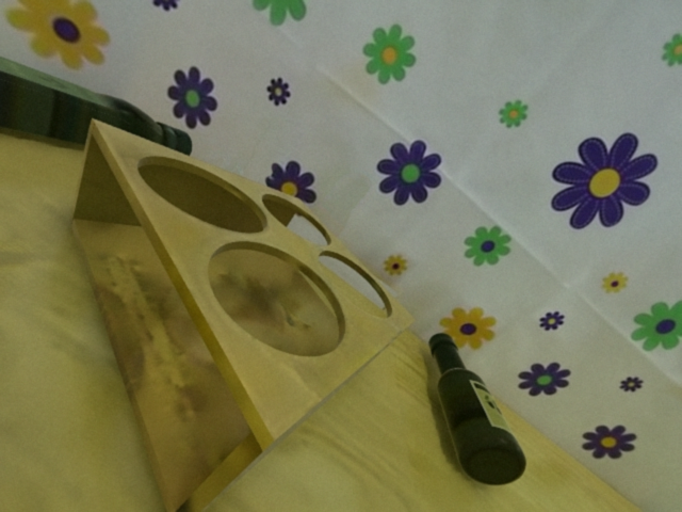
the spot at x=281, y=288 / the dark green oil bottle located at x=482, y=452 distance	198 mm
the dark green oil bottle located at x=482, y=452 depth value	171 mm
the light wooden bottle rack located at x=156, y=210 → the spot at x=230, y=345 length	66 mm
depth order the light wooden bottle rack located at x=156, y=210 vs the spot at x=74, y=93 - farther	the spot at x=74, y=93
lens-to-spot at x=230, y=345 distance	69 mm
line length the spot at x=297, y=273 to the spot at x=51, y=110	215 mm
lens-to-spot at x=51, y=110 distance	163 mm
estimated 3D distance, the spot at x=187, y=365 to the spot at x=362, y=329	88 mm
